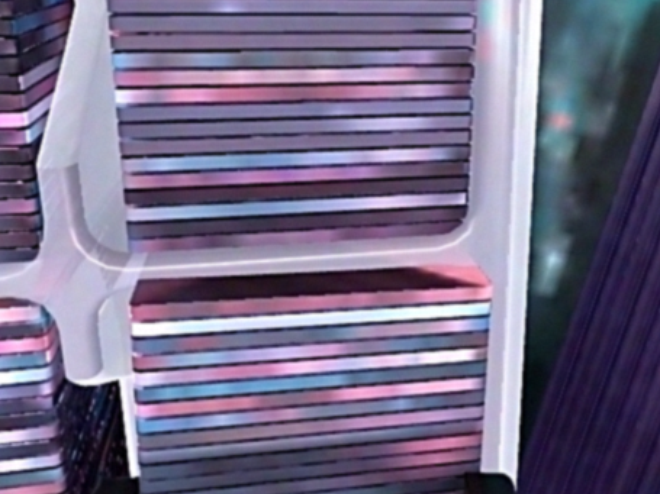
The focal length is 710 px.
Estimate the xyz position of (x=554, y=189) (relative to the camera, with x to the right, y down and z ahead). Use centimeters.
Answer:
(5.0, -1.3, 15.2)

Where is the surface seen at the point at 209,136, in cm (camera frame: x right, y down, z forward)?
(-1.6, -1.5, 9.6)

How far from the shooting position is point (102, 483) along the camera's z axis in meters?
0.11

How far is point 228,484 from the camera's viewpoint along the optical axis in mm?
105

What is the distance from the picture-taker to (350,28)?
9.1 centimetres

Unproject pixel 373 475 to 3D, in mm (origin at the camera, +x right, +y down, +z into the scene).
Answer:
(7, 32, 108)

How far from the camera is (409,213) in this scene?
0.337ft

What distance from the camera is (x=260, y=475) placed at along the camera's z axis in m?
0.10

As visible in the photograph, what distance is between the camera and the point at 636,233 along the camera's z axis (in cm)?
14.9

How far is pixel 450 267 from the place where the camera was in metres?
0.10

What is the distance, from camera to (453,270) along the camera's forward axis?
10.4 cm

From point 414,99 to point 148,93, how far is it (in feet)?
0.12

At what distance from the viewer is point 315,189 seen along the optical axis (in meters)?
0.10
